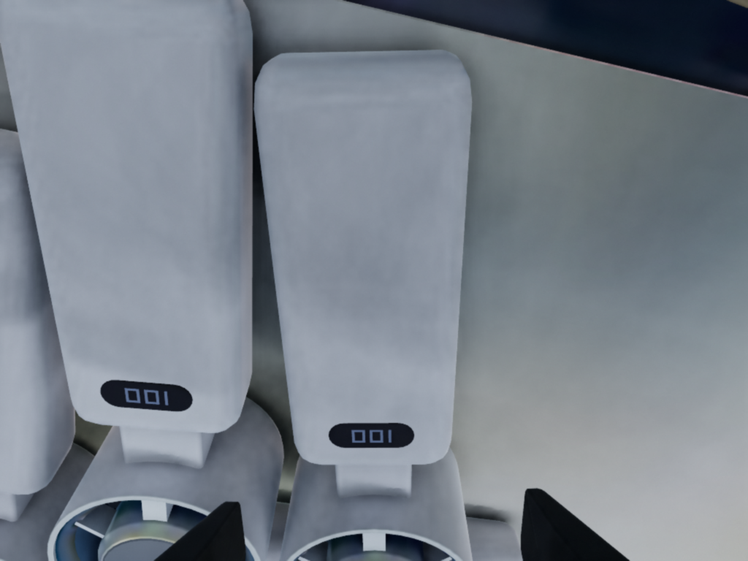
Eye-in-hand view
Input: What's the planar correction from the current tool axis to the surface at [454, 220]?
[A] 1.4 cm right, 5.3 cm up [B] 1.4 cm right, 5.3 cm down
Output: [A] 1.4 cm right, 5.3 cm up
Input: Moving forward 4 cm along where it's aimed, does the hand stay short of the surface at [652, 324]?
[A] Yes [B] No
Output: [A] Yes
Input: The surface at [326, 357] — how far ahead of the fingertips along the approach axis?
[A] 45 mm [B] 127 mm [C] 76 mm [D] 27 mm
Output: [D] 27 mm
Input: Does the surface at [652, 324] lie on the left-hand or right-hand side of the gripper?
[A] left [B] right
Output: [B] right
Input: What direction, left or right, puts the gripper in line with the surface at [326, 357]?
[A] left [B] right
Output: [A] left
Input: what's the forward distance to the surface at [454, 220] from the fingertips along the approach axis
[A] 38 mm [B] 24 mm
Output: [B] 24 mm
